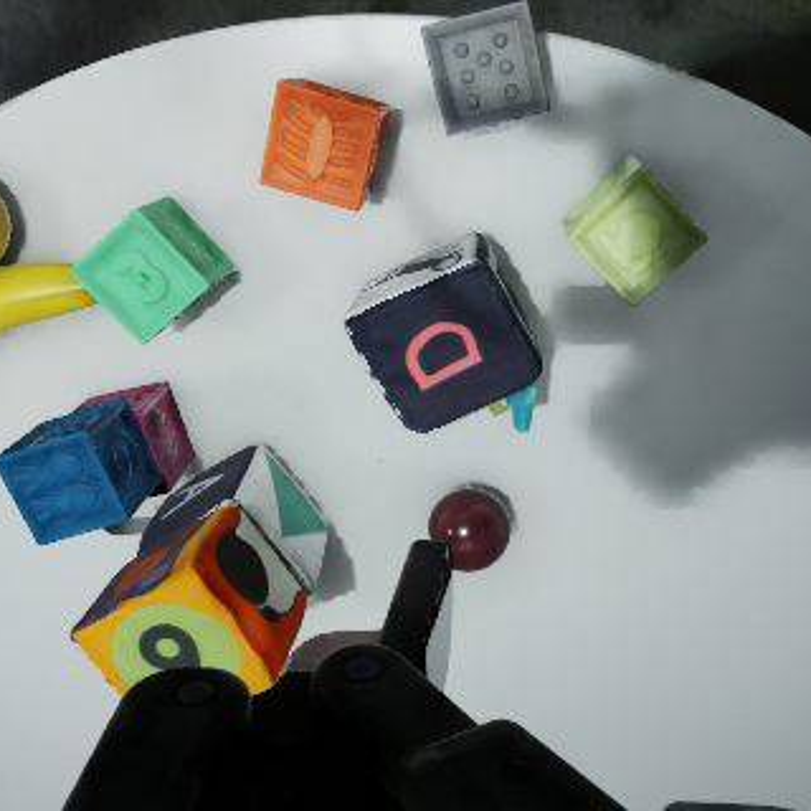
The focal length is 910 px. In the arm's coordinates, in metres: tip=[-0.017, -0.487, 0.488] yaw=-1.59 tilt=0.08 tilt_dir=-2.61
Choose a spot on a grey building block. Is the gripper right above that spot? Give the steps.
Grey building block: at (467, 74)
Going straight down, the gripper lands at: (559, 218)
Gap right in the picture ≈ -0.055 m
Gap up in the picture ≈ 0.078 m
Picture right, in the arm's axes = (cos(yaw), sin(yaw)) = (cos(-1.59), sin(-1.59)) = (-0.019, -1.000)
Picture up, in the arm's axes = (-sin(yaw), cos(yaw)) = (1.000, -0.019)
Move = gap right * picture right + gap up * picture up = -0.055 * (-0.019, -1.000) + 0.078 * (1.000, -0.019) = (0.079, 0.054) m
Target = tip + move = (-0.017, -0.487) + (0.079, 0.054) = (0.062, -0.433) m
Length of the move = sqrt(0.079^2 + 0.054^2) = 0.096 m
Lined up (within 0.02 m)? 0.096 >= 0.02, so no
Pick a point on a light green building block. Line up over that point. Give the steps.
Light green building block: at (622, 216)
Going straight down, the gripper lands at: (559, 218)
Gap right in the picture ≈ 0.030 m
Gap up in the picture ≈ 0.011 m
Picture right, in the arm's axes = (cos(yaw), sin(yaw)) = (cos(-1.59), sin(-1.59)) = (-0.019, -1.000)
Picture up, in the arm's axes = (-sin(yaw), cos(yaw)) = (1.000, -0.019)
Move = gap right * picture right + gap up * picture up = 0.030 * (-0.019, -1.000) + 0.011 * (1.000, -0.019) = (0.010, -0.030) m
Target = tip + move = (-0.017, -0.487) + (0.010, -0.030) = (-0.007, -0.517) m
Length of the move = sqrt(0.010^2 + (-0.030)^2) = 0.032 m
Lined up already (within 0.02 m)? 0.032 >= 0.02, so no
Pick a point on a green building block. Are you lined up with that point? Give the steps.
Green building block: at (158, 282)
Going straight down, the gripper lands at: (559, 218)
Gap right in the picture ≈ -0.219 m
Gap up in the picture ≈ -0.035 m
Picture right, in the arm's axes = (cos(yaw), sin(yaw)) = (cos(-1.59), sin(-1.59)) = (-0.019, -1.000)
Picture up, in the arm's axes = (-sin(yaw), cos(yaw)) = (1.000, -0.019)
Move = gap right * picture right + gap up * picture up = -0.219 * (-0.019, -1.000) + (-0.035) * (1.000, -0.019) = (-0.031, 0.220) m
Target = tip + move = (-0.017, -0.487) + (-0.031, 0.220) = (-0.048, -0.267) m
Length of the move = sqrt((-0.031)^2 + 0.220^2) = 0.222 m
Lined up (within 0.02 m)? 0.222 >= 0.02, so no
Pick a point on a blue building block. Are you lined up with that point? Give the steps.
Blue building block: at (100, 444)
Going straight down, the gripper lands at: (559, 218)
Gap right in the picture ≈ -0.242 m
Gap up in the picture ≈ -0.114 m
Picture right, in the arm's axes = (cos(yaw), sin(yaw)) = (cos(-1.59), sin(-1.59)) = (-0.019, -1.000)
Picture up, in the arm's axes = (-sin(yaw), cos(yaw)) = (1.000, -0.019)
Move = gap right * picture right + gap up * picture up = -0.242 * (-0.019, -1.000) + (-0.114) * (1.000, -0.019) = (-0.109, 0.244) m
Target = tip + move = (-0.017, -0.487) + (-0.109, 0.244) = (-0.126, -0.243) m
Length of the move = sqrt((-0.109)^2 + 0.244^2) = 0.267 m
Lined up (within 0.02 m)? 0.267 >= 0.02, so no
